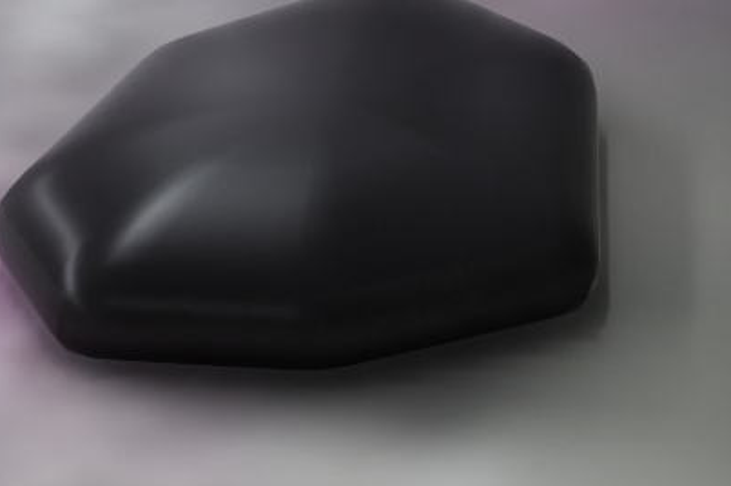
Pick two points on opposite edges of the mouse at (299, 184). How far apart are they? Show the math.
Real span ≈ 9.1 cm
Endpoints: (11, 184), (598, 184)
Apparent span = 598 - 11 = 587 px
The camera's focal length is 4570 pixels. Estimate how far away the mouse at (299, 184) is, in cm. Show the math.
Depth = focal length × real span / apparent span = 4570 × 9.1 / 587 = 70.8 cm
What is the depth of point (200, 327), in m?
0.685
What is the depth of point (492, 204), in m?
0.698
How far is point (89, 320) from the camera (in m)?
0.686
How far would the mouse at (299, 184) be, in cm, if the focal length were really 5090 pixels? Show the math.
Depth = focal length × real span / apparent span = 5090 × 9.1 / 587 = 78.9 cm
